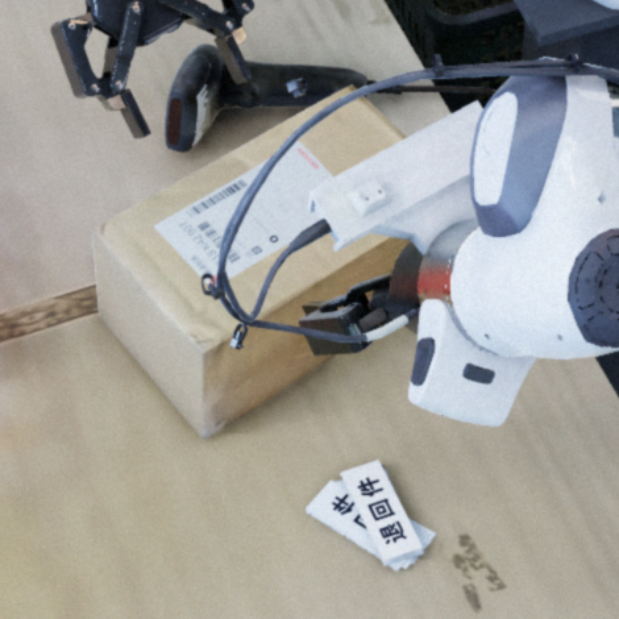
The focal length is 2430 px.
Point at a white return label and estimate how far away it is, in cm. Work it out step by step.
Pixel: (365, 494)
Endpoints: (363, 518), (398, 501)
Span in pixels = sqrt((398 - 363)^2 + (518 - 501)^2) = 39 px
Real span: about 2.9 cm
Depth = focal length * real span / span in pixels = 2430 * 2.9 / 39 = 180.7 cm
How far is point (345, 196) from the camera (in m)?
1.525
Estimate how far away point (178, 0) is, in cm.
179.9
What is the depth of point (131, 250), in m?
1.766
